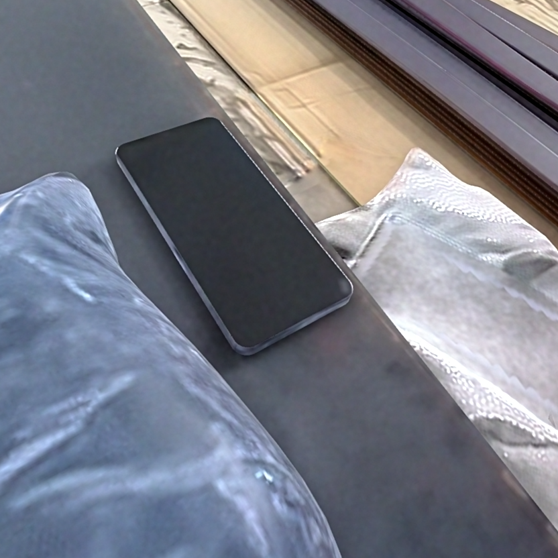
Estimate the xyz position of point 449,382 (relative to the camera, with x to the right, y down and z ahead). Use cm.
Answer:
(9.1, 5.5, 24.9)

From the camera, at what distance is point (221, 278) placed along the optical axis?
0.245m

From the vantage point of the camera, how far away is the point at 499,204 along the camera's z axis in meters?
0.345

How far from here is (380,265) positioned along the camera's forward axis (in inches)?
11.76

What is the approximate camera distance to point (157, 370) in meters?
0.144

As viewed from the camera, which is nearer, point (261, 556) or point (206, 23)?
point (261, 556)

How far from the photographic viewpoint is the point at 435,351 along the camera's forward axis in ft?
0.848

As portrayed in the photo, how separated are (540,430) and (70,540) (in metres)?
0.231

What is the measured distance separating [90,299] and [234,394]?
0.202 ft

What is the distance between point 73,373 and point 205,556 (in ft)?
0.200

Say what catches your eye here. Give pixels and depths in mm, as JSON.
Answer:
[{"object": "black smartphone", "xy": [228, 205], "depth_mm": 272}, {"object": "purple belt", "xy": [434, 8], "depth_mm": 480}]

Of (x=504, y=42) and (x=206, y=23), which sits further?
(x=206, y=23)

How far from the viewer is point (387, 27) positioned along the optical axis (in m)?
0.482

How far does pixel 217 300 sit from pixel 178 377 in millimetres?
94

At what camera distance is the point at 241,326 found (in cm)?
23.1

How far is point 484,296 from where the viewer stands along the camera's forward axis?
29.4 centimetres

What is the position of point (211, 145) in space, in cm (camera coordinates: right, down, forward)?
(-4.4, -8.7, 29.8)

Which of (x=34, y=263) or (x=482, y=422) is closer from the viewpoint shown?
(x=34, y=263)
